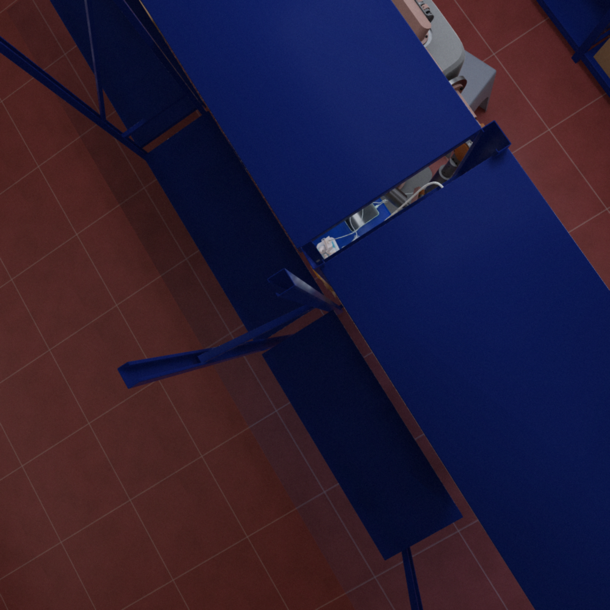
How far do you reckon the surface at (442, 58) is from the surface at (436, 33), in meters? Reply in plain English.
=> A straight line from the surface at (442, 58) to the surface at (436, 33) would be 0.09 m long.
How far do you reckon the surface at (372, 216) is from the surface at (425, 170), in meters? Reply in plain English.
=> A straight line from the surface at (372, 216) to the surface at (425, 170) would be 0.99 m long.
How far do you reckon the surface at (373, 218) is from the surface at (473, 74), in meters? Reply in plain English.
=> A straight line from the surface at (373, 218) to the surface at (473, 74) would be 1.06 m long.
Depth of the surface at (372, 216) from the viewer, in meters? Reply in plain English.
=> The surface at (372, 216) has a depth from the camera of 1.95 m.
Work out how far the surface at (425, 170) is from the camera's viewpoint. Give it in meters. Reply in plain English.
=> The range from the camera to the surface at (425, 170) is 2.71 m.
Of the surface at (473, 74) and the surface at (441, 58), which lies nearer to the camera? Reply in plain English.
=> Of the surface at (441, 58) and the surface at (473, 74), the one nearer the lens is the surface at (441, 58).
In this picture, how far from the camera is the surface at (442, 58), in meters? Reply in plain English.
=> Seen from the camera, the surface at (442, 58) lies at a depth of 1.36 m.
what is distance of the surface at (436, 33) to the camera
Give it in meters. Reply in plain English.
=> The range from the camera to the surface at (436, 33) is 1.37 m.
